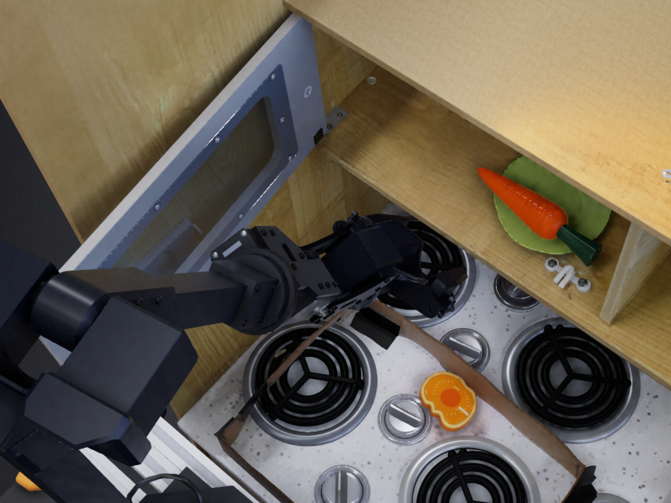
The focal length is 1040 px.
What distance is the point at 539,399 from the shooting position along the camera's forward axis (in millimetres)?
1031

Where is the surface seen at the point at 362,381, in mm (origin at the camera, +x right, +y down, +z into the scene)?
(27, 132, 1050)

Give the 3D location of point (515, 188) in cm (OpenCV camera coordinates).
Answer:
(14.7, -5.1, 84.9)

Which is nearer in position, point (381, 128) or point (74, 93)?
point (74, 93)

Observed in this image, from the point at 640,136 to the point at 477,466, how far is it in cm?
42.5

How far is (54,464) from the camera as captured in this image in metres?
0.436

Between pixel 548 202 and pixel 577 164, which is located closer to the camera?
pixel 577 164

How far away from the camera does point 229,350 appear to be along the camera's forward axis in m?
1.058

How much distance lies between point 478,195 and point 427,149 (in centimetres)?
6.5

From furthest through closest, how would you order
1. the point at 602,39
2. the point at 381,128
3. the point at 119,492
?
the point at 381,128 > the point at 602,39 > the point at 119,492

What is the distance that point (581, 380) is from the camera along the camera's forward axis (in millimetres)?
1038

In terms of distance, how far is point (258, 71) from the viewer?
2.502 feet

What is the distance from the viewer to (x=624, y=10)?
2.448ft

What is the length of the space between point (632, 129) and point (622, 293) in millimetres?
145

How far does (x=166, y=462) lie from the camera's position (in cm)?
76.8

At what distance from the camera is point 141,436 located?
1.291ft

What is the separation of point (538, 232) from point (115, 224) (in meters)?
0.341
